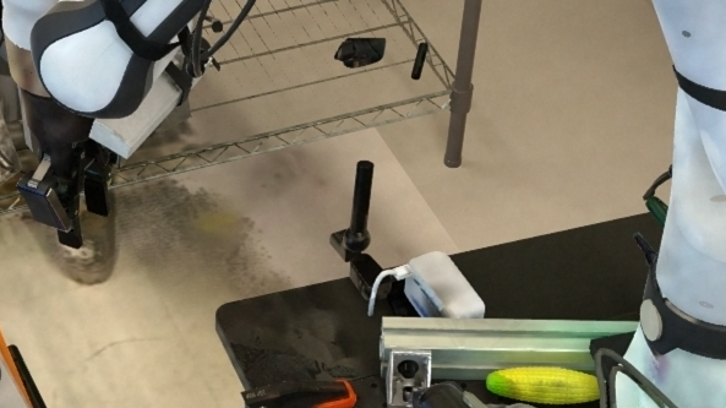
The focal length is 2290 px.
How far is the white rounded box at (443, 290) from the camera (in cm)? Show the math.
Actual span ≈ 5.3 cm
Opposite edges: (417, 311), (463, 276)
Apparent span = √((463 - 417)² + (311 - 276)²) = 58 px
Distance from the camera = focal length × actual span / apparent span = 2290 × 5.3 / 58 = 209.3 cm
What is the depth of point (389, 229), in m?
3.286
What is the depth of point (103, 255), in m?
3.209
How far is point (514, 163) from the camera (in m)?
3.408
